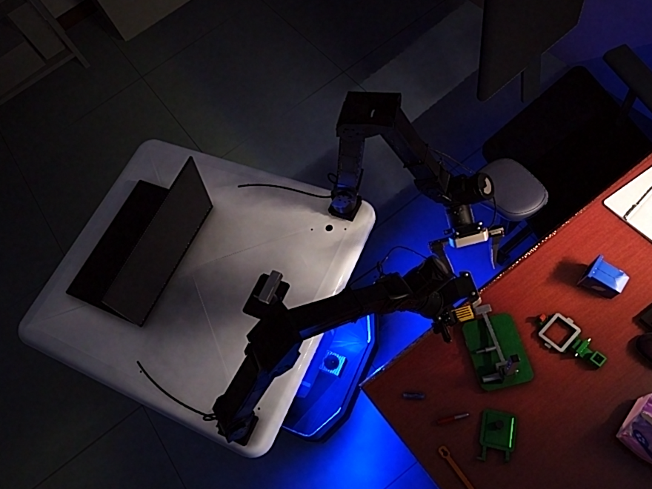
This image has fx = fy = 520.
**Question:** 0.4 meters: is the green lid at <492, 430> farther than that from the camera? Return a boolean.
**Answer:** true

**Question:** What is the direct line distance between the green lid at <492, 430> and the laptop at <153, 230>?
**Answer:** approximately 0.84 meters

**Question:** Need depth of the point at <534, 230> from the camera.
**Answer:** approximately 1.56 meters

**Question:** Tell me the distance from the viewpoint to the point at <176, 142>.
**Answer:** approximately 2.62 meters

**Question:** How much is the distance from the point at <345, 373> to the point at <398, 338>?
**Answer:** approximately 0.27 meters

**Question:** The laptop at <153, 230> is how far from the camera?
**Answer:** approximately 1.18 meters

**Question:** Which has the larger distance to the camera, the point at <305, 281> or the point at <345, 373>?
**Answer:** the point at <345, 373>

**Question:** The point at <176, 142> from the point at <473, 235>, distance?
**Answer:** approximately 1.92 meters

